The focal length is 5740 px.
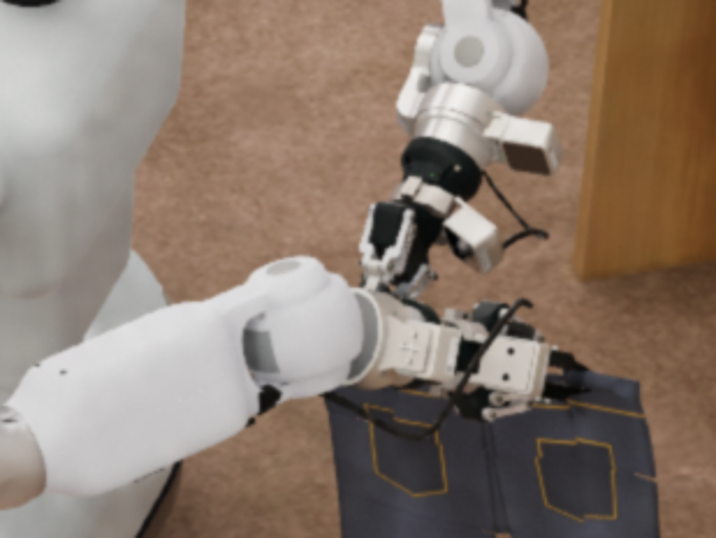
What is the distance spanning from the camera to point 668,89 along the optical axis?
5.27 m

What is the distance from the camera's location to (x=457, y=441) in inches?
181.32

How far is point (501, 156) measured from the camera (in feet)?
15.40

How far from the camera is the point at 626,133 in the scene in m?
5.29

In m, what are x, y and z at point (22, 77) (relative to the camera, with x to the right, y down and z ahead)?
(-0.258, -0.147, 4.420)

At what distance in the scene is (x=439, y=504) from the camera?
4.66 m

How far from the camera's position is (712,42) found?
17.190 ft

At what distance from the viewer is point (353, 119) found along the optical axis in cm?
556.3

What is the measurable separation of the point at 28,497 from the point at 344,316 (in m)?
0.28

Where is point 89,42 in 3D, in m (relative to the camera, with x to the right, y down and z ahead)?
(-0.208, -0.175, 4.462)

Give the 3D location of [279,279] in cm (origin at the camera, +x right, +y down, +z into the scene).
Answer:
(-5.8, 0.8, 426.6)

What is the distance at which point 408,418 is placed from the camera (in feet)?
15.11

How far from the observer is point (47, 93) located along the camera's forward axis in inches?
173.86
